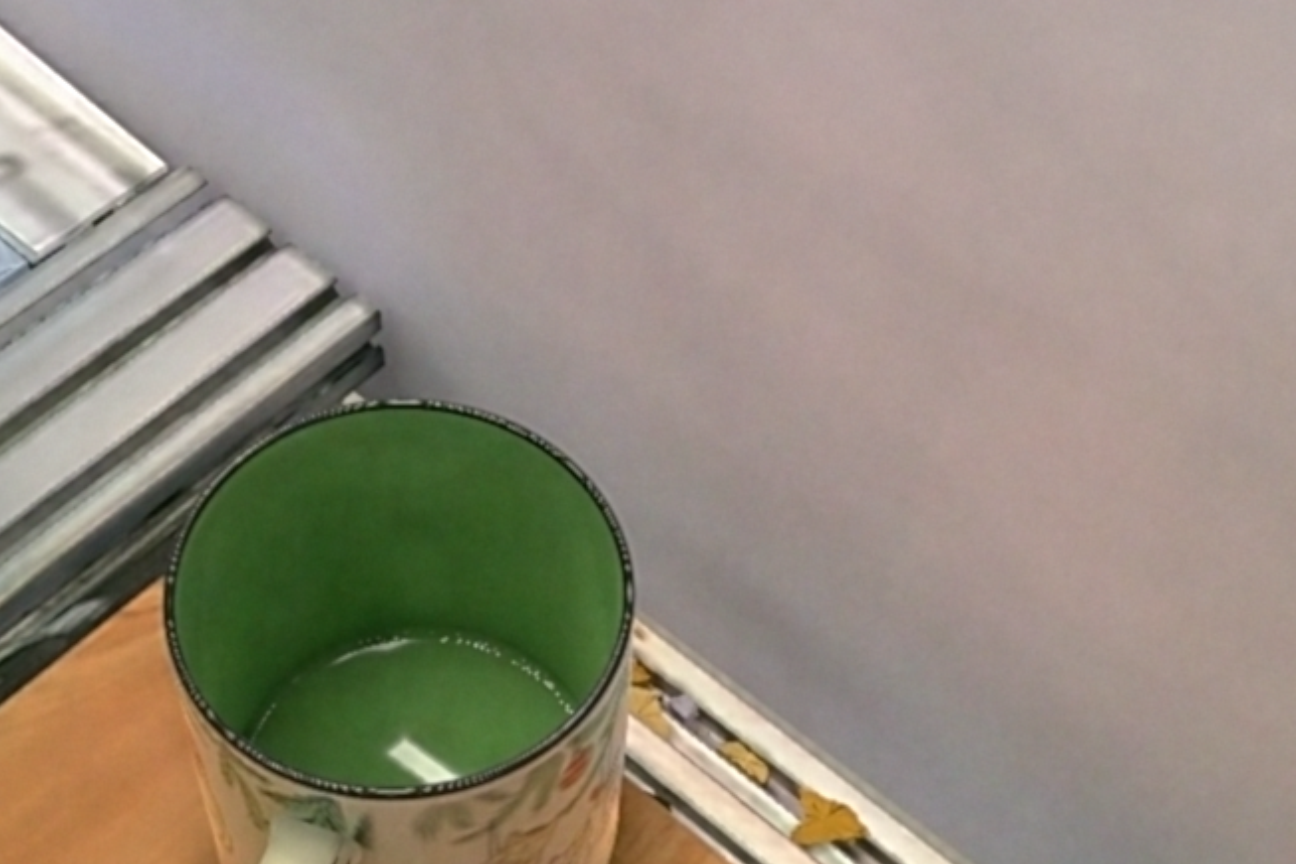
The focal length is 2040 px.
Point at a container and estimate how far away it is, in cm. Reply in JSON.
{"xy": [348, 769], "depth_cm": 52.0}
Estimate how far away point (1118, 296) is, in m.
0.413
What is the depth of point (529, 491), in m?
0.482
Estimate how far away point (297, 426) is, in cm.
46.4
